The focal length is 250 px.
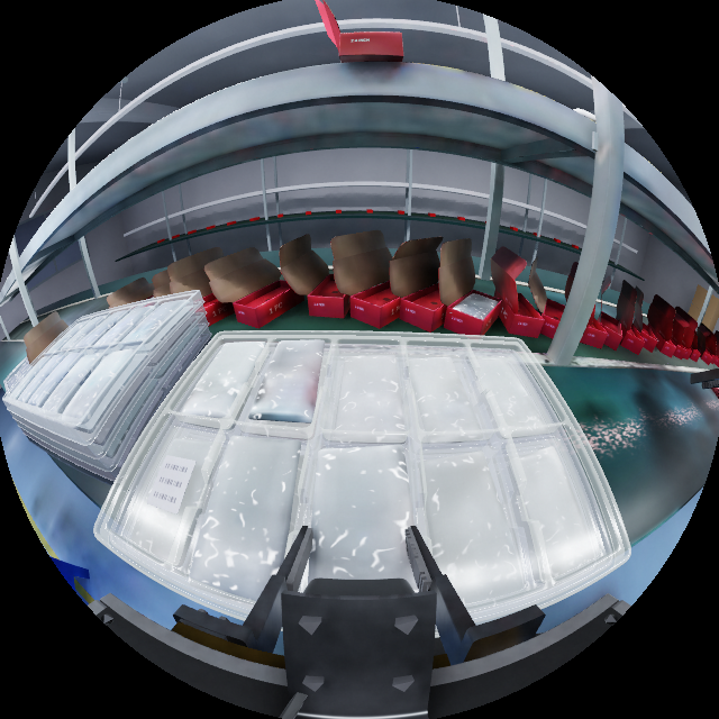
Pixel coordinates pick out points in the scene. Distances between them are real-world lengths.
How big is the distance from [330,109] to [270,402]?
49.1cm

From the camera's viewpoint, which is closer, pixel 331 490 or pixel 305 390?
pixel 331 490

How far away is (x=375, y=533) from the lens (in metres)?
0.127

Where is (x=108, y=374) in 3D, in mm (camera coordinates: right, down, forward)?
(-274, 17, 179)

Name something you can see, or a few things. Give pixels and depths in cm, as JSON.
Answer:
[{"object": "red box", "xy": [453, 287], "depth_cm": 42.2}, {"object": "grey slanting strut", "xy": [599, 252], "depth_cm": 22.5}]

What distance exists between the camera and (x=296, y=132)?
0.410m

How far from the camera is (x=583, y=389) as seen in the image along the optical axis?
0.298 meters

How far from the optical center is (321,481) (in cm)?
15.8

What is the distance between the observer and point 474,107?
0.586 ft

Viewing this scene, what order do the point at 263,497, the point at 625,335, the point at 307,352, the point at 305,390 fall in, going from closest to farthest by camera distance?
the point at 263,497 → the point at 305,390 → the point at 307,352 → the point at 625,335

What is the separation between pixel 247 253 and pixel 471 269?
1.630 ft

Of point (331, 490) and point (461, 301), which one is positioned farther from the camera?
point (461, 301)

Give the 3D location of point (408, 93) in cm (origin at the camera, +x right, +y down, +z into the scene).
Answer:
(5.9, -31.9, 17.9)

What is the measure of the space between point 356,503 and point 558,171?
0.884 meters

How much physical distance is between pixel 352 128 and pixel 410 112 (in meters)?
0.184

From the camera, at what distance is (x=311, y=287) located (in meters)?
0.476

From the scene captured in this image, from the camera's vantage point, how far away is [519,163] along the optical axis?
1.423 feet

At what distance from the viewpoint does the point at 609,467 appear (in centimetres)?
18.3
